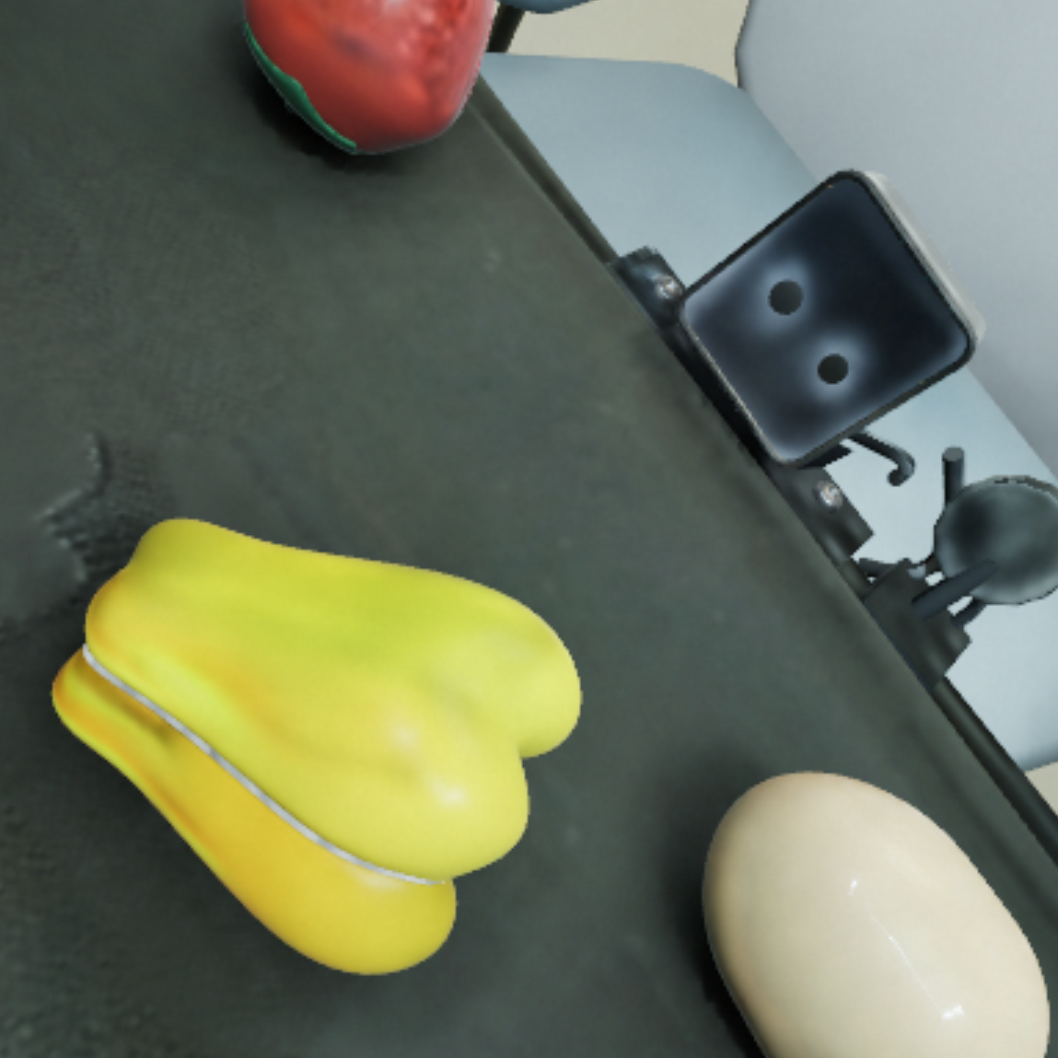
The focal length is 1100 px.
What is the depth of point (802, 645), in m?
0.231
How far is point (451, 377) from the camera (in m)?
0.215
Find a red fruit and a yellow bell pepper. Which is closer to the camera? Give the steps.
Red fruit: pixel (407, 9), depth ≈ 19.1 cm
Yellow bell pepper: pixel (429, 749), depth ≈ 11.9 cm
Depths: 11.9 < 19.1
Closer to the camera: yellow bell pepper
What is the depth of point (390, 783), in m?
0.119
